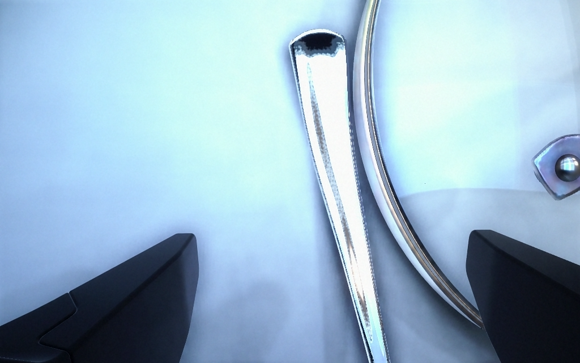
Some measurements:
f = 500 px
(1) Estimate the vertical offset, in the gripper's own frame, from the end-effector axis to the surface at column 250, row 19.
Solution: 4.7 centimeters up.
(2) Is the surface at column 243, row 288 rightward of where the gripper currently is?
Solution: No.
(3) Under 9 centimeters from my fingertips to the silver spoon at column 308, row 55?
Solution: Yes.
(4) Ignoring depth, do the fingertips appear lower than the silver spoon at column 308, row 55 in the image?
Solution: Yes.
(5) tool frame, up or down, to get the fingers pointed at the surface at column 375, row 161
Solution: Up.
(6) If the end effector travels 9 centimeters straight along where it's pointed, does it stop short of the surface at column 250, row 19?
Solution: No.
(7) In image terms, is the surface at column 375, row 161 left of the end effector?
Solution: No.
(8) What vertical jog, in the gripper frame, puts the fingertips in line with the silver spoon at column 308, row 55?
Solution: 3.7 centimeters up.
